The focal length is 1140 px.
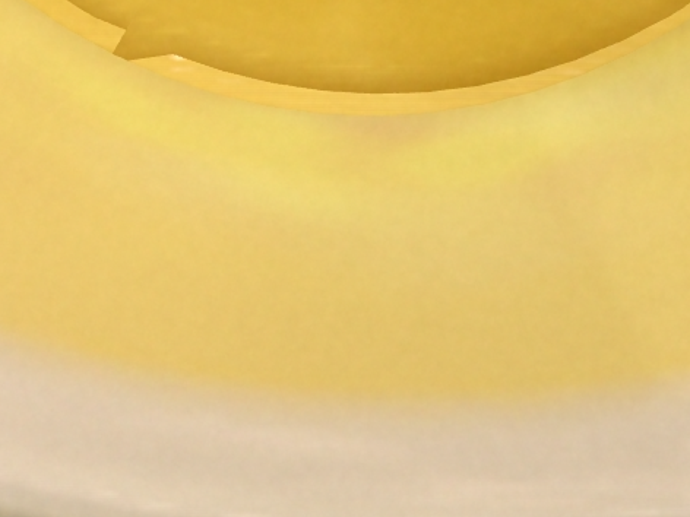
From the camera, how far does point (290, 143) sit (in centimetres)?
7.1

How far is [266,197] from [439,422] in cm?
2.3

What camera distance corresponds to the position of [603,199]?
0.061m

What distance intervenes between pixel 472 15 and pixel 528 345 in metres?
0.039

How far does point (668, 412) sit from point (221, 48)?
4.7 centimetres

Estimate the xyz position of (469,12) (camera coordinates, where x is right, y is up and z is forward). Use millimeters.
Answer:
(9, 17, 81)

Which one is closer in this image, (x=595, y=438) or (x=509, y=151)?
(x=595, y=438)

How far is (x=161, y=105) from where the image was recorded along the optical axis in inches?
2.82

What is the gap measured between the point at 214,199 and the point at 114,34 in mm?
22

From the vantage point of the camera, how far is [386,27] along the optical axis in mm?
81

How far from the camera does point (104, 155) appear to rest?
62 millimetres

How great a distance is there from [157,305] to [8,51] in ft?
0.088

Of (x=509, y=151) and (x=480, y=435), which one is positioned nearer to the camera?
(x=480, y=435)

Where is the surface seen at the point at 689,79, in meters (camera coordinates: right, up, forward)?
(0.021, 0.011, 0.071)

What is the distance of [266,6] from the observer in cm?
8.1

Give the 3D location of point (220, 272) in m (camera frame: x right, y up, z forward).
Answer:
(-0.006, -0.001, 0.053)

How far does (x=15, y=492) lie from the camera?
38 millimetres

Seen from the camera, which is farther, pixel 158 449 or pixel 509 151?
pixel 509 151

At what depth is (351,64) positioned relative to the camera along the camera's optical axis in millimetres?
80

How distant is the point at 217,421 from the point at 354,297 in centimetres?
1.2

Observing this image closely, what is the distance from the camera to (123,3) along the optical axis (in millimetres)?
79
